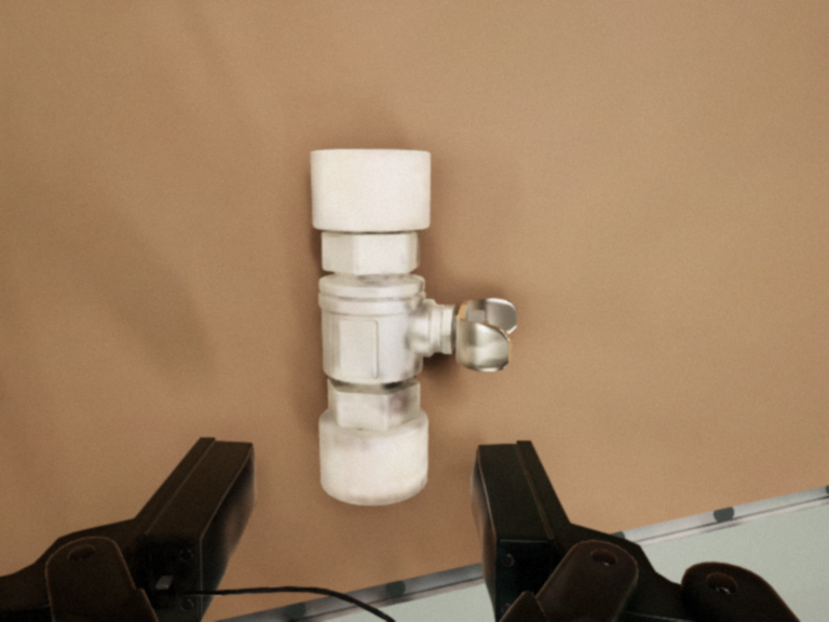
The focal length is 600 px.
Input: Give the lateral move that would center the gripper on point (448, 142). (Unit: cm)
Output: 2.4 cm right
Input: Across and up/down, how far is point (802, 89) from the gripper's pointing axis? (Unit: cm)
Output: 13.0 cm right, 10.6 cm up
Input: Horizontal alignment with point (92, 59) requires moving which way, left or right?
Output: Left
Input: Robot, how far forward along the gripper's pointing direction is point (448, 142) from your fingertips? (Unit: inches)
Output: About 1.2 in
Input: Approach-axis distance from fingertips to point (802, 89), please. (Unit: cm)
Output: About 2.9 cm
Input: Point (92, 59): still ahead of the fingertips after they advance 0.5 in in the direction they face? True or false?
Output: True
